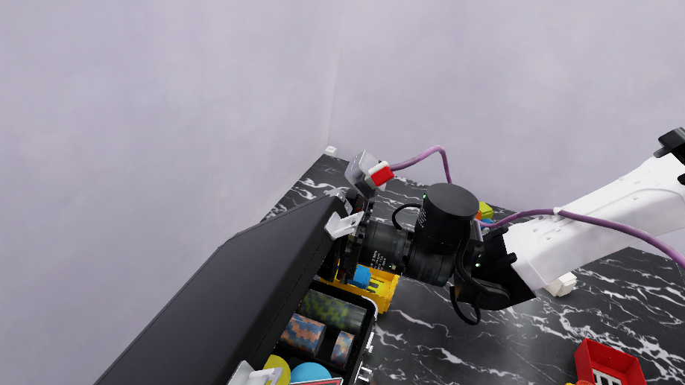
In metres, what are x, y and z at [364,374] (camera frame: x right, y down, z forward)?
(0.024, 0.203, 0.451)

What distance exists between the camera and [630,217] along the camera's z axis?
0.389 metres

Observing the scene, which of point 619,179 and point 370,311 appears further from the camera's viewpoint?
point 370,311

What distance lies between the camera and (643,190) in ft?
1.262

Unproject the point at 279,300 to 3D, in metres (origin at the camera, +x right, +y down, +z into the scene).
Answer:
(-0.050, 0.085, 0.319)

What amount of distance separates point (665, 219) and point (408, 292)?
0.324 meters

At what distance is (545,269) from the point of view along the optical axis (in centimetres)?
43.4

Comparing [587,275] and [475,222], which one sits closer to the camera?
[475,222]

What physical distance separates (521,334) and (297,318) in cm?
31.5

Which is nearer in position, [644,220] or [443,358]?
[644,220]

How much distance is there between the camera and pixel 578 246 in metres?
0.418

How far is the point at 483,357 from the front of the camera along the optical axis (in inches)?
20.65

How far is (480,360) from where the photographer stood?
0.521 meters

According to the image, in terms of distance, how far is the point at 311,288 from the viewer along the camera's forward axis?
55.4 cm

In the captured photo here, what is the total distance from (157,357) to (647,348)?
2.071 feet

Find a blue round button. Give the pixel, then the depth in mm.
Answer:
[304,374], 448 mm

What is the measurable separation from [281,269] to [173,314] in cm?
15.1

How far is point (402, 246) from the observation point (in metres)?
0.467
